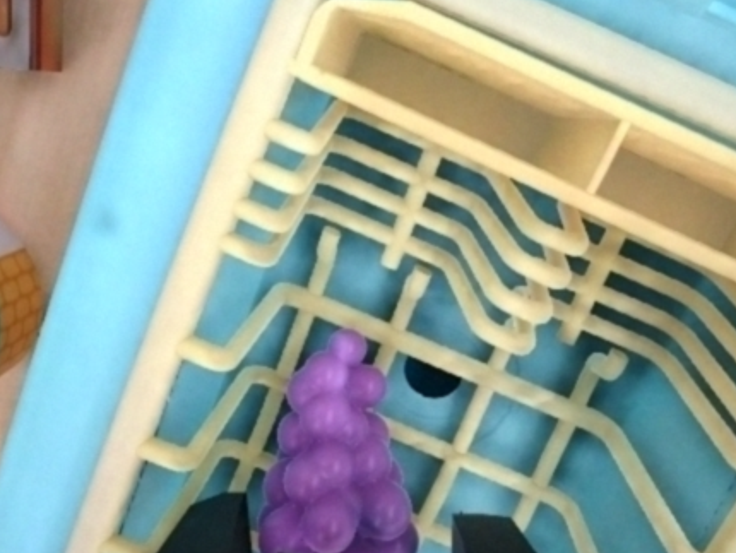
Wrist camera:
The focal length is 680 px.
<question>Estimate how far from the lens the purple grapes seen at (x=338, y=517) is.
[a] 0.04 m
[b] 0.08 m
[c] 0.15 m</question>
<answer>[c] 0.15 m</answer>
<question>How far away does the yellow dish rack seen at (x=735, y=204) sit from the point where this was shot?
[a] 0.16 m
[b] 0.29 m</question>
<answer>[a] 0.16 m</answer>
<question>How far is it from the purple grapes seen at (x=338, y=517) over to the surface at (x=510, y=360)?
[a] 0.07 m
[b] 0.13 m</question>
<answer>[a] 0.07 m</answer>
<question>Please report the distance between the lens and the surface at (x=77, y=442).
[a] 0.09 m
[b] 0.15 m</question>
<answer>[b] 0.15 m</answer>
<question>Say the depth of the surface at (x=385, y=168).
[a] 0.70 m
[b] 0.43 m
[c] 0.26 m
[d] 0.16 m</question>
<answer>[d] 0.16 m</answer>
<question>How far does the yellow dish rack seen at (x=735, y=204) sit from the surface at (x=204, y=74)?
[a] 0.06 m
[b] 0.02 m
[c] 0.12 m
[d] 0.03 m</question>
<answer>[c] 0.12 m</answer>
<question>How do the surface at (x=510, y=360) and the surface at (x=12, y=468) compare, which is closer to the camera?
[a] the surface at (x=510, y=360)
[b] the surface at (x=12, y=468)</question>
<answer>[b] the surface at (x=12, y=468)</answer>
